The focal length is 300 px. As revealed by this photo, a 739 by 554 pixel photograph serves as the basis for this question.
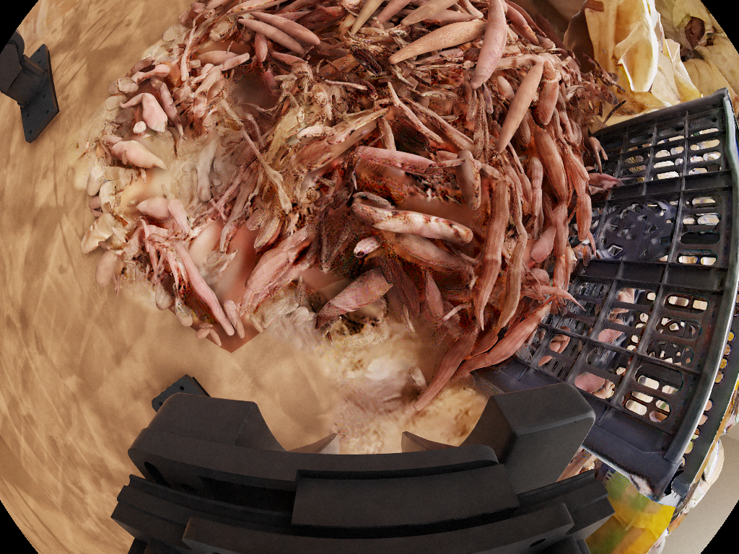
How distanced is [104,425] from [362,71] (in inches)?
21.10

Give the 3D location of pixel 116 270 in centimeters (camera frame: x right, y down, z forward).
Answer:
(-29.1, -0.8, 25.6)

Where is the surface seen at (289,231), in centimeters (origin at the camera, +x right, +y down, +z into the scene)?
(-8.2, -4.6, 29.4)

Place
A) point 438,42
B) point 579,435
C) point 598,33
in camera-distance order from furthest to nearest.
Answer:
point 598,33, point 438,42, point 579,435

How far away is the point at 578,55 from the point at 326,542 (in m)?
0.62

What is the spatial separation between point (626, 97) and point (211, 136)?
584mm

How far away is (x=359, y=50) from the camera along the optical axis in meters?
0.20

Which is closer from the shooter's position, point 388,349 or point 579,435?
point 579,435

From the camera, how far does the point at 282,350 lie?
1.009 feet

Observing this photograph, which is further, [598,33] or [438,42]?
[598,33]

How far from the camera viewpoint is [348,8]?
0.21 meters

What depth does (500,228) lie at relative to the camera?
252mm

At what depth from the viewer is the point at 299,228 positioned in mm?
295

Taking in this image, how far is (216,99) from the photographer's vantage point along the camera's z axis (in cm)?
23.7

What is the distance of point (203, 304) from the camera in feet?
0.93

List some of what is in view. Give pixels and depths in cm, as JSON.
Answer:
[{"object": "pale pink root", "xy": [493, 39], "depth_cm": 19.6}]

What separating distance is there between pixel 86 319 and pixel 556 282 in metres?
0.56

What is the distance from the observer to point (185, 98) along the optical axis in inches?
9.22
